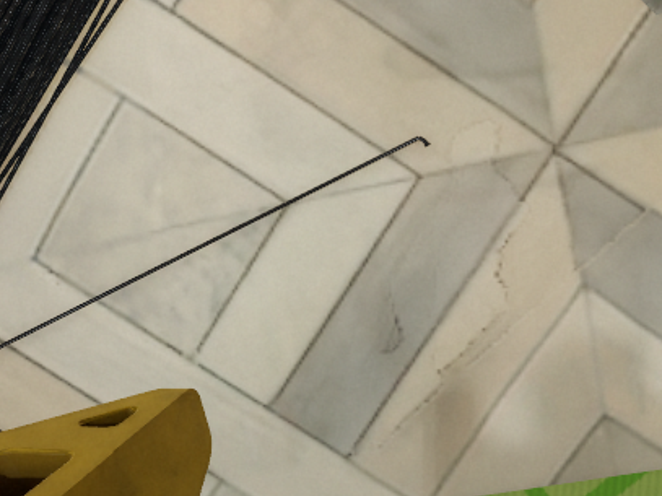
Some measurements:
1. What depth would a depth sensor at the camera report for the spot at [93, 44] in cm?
39 cm
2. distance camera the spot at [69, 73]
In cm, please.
39 cm
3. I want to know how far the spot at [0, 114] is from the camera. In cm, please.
40 cm
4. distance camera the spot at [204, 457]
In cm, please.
10 cm
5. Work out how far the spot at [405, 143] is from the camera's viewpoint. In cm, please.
36 cm
